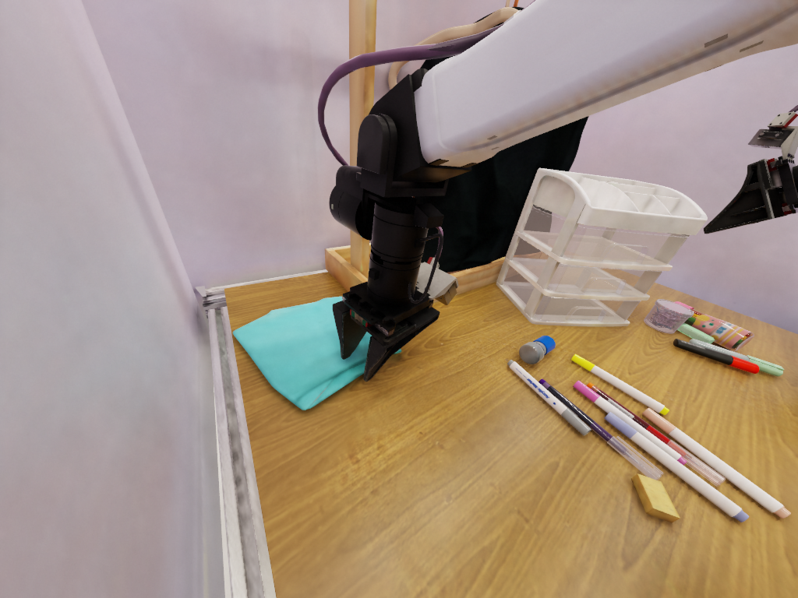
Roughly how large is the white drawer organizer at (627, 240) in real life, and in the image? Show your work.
Actual size ≈ 33.7 cm
Edge pixels: (574, 326), (627, 179)
Apparent size = √((627 - 574)² + (326 - 179)²) = 156 px
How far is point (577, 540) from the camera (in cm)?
21.9
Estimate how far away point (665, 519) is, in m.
0.239
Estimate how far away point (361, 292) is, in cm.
29.7
